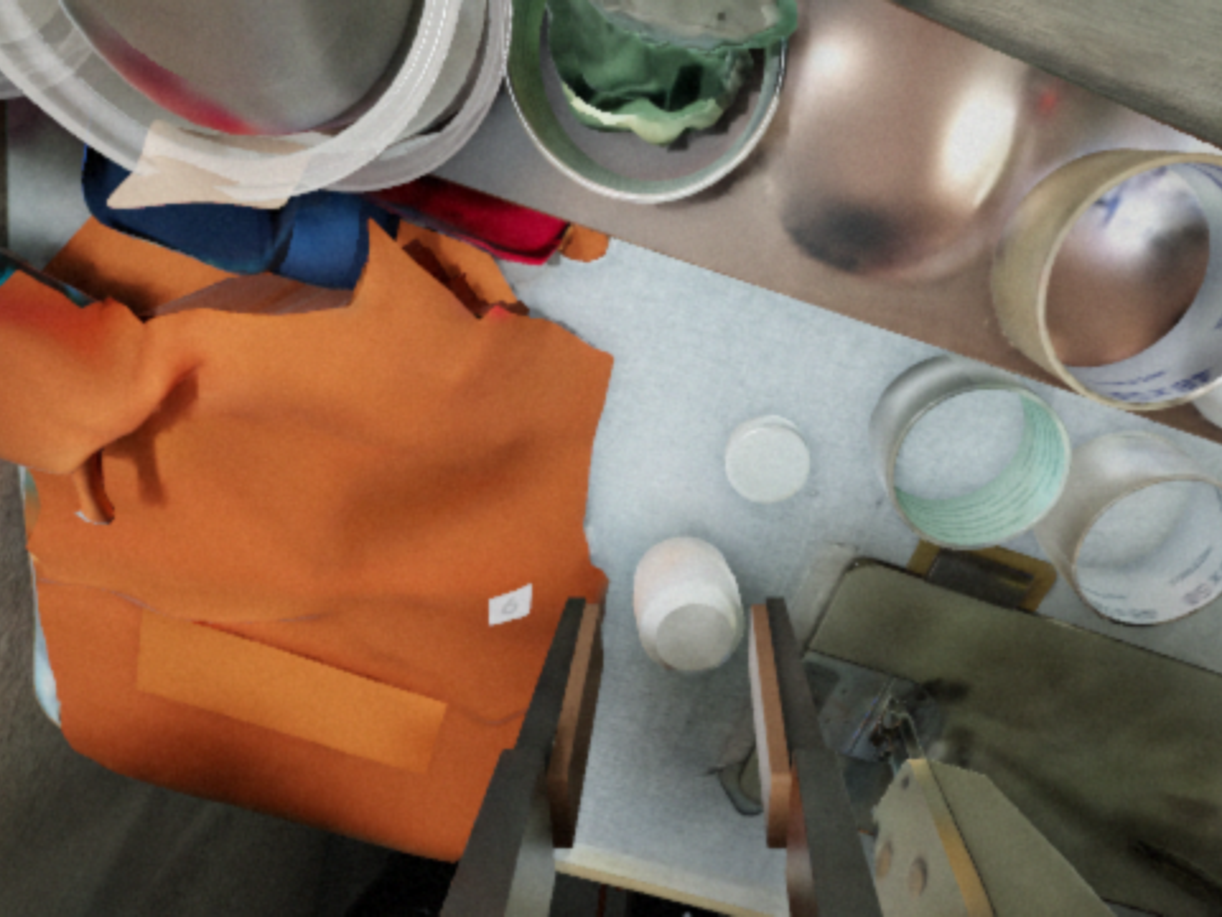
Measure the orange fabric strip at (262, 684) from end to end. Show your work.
Real size ≈ 16.5 cm
Endpoints: (140, 647), (435, 738)
Size in the image = √((435 − 140)² + (738 − 647)²) = 309 px
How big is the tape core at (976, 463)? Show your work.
Real size ≈ 9.2 cm
Endpoints: (893, 380), (1037, 524)
Size in the image = √((1037 − 893)² + (524 − 380)²) = 204 px
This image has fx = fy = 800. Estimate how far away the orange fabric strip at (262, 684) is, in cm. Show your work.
Distance from the camera = focal length × real size / size in the image = 800 × 16.5 / 309 = 42.7 cm
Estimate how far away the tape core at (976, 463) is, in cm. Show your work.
Distance from the camera = focal length × real size / size in the image = 800 × 9.2 / 204 = 36.1 cm
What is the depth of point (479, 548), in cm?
40.2
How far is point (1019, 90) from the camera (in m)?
0.28
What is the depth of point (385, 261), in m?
0.29
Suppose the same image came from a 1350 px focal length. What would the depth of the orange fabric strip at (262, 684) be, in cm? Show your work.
Distance from the camera = focal length × real size / size in the image = 1350 × 16.5 / 309 = 72.1 cm
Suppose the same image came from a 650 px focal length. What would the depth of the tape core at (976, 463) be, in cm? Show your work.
Distance from the camera = focal length × real size / size in the image = 650 × 9.2 / 204 = 29.3 cm
